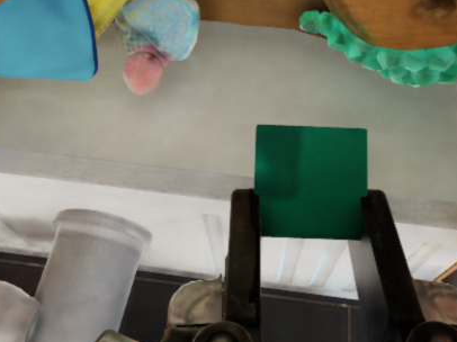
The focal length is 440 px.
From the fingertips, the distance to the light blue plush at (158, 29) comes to one hundred three millimetres.
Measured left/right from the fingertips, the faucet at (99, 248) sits eighty-two millimetres left.
